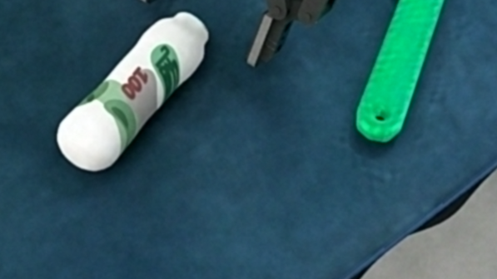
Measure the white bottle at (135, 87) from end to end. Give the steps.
Physical span: about 11.2 cm
Endpoints: (70, 161), (197, 18)
Span in pixels = sqrt((197 - 70)^2 + (161 - 18)^2) = 191 px
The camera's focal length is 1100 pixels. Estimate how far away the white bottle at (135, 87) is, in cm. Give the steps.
Depth = focal length * physical span / span in pixels = 1100 * 11.2 / 191 = 64.5 cm
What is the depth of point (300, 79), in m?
0.678
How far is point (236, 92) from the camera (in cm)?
66.7
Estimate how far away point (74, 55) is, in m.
0.664
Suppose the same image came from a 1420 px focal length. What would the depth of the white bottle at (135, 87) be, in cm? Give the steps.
Depth = focal length * physical span / span in pixels = 1420 * 11.2 / 191 = 83.3 cm
